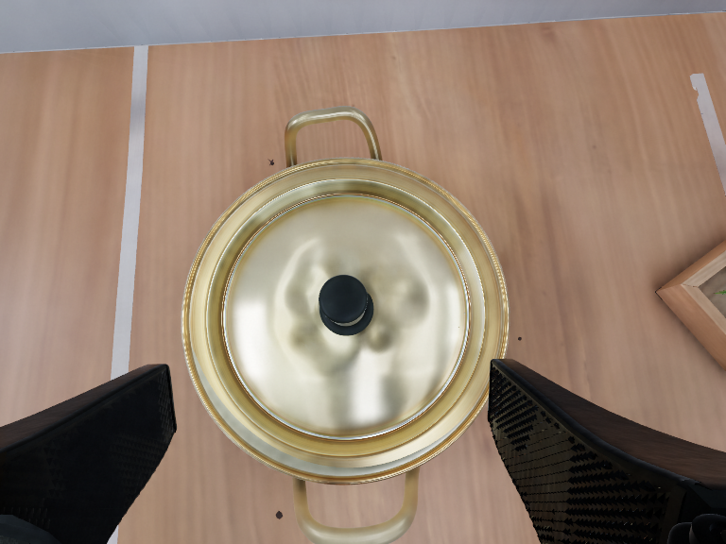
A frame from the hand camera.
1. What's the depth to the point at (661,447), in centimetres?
6.2 centimetres
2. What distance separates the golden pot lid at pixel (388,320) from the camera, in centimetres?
20.4 centimetres
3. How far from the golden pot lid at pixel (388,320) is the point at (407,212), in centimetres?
6.4 centimetres
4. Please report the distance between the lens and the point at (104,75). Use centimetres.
32.7 centimetres
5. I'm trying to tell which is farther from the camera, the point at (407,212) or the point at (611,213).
The point at (611,213)
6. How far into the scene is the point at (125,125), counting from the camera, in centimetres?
31.6 centimetres
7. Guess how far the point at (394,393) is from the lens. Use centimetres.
20.1 centimetres
